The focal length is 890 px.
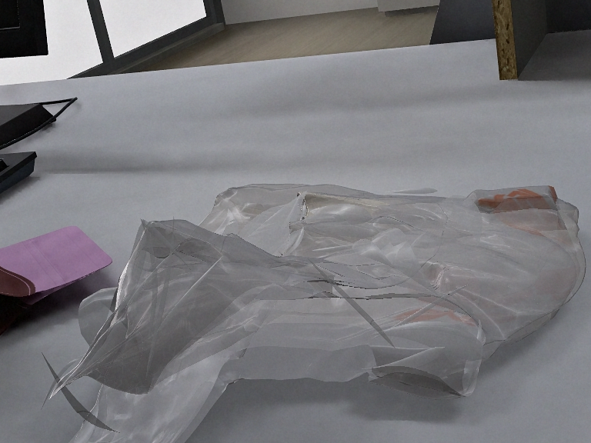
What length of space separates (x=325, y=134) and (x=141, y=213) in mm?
177

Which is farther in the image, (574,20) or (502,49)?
(574,20)

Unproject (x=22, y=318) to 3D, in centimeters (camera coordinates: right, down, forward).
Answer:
(-15.0, 5.3, 49.2)

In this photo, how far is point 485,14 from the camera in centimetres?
93.5

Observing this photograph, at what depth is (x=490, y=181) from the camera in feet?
1.82

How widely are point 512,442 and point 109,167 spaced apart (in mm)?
504

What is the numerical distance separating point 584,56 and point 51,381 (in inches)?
22.88

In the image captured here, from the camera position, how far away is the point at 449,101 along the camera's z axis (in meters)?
0.74

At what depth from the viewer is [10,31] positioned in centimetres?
75.2

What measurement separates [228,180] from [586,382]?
0.36 meters

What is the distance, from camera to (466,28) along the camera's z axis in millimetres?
948

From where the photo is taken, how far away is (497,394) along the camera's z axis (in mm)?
344

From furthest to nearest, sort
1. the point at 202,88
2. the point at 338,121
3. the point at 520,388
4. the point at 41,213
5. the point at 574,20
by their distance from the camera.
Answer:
1. the point at 202,88
2. the point at 574,20
3. the point at 338,121
4. the point at 41,213
5. the point at 520,388

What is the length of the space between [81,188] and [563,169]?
366mm

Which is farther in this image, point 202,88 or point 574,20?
point 202,88

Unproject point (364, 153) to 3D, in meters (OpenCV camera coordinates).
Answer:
(0.051, -0.050, 0.655)

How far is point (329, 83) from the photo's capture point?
0.88 metres

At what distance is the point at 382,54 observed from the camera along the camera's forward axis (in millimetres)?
965

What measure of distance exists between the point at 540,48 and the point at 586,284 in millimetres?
500

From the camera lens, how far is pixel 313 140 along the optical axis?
710 mm

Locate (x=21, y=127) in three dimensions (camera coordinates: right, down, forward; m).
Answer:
(-0.276, -0.095, 0.903)

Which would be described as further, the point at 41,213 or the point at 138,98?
the point at 138,98

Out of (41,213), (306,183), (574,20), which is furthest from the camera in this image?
(574,20)
